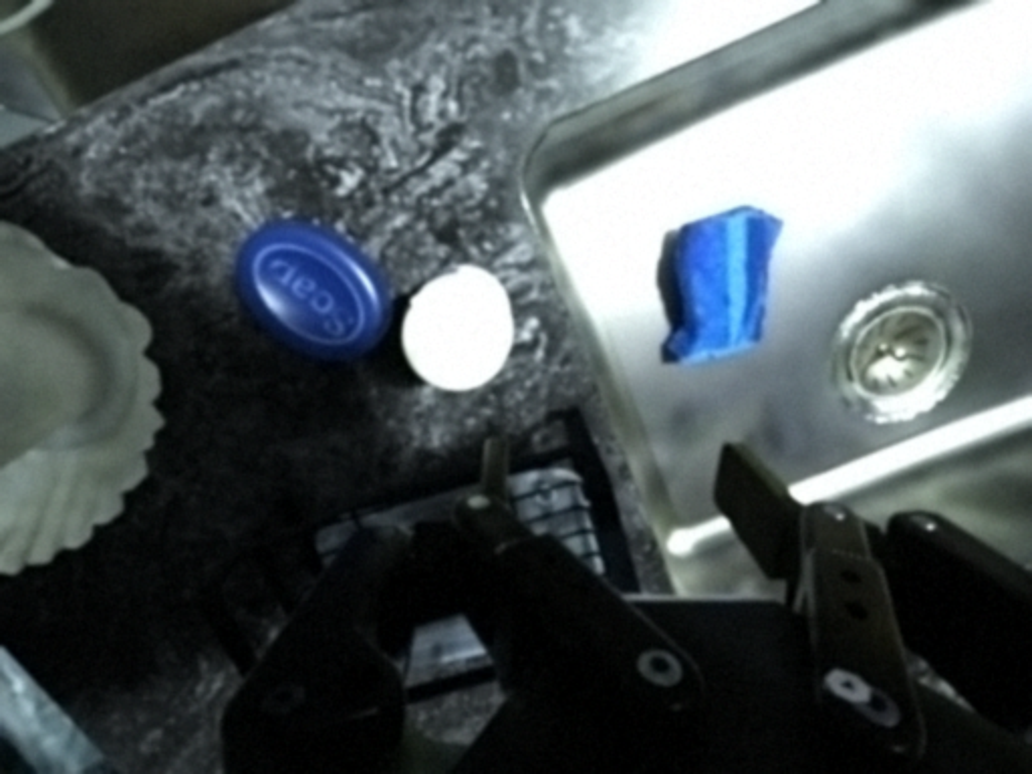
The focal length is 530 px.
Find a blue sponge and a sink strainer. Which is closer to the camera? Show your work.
Blue sponge: pixel (706, 273), depth ≈ 40.1 cm
Sink strainer: pixel (910, 333), depth ≈ 47.7 cm
Comparison: 40.1 < 47.7
Closer to the camera: blue sponge
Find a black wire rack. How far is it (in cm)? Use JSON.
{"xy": [410, 508], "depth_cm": 30.5}
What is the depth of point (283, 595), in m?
0.275
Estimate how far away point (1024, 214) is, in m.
0.429
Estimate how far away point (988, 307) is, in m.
0.454
